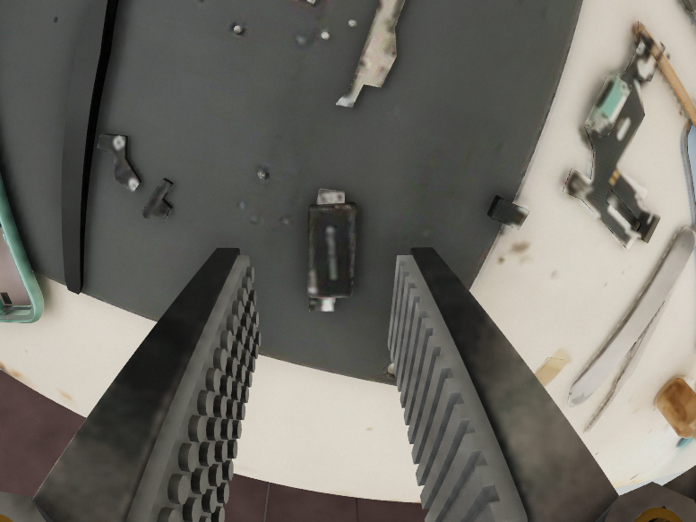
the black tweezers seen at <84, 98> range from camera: 74 millimeters
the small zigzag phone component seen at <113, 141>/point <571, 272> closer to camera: the small zigzag phone component seen at <113, 141>
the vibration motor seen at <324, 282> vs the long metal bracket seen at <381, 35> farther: the vibration motor
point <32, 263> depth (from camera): 100 millimeters
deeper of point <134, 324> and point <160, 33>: point <134, 324>
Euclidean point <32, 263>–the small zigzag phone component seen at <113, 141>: 64 millimeters
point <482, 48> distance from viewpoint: 80 millimeters
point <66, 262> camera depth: 97 millimeters
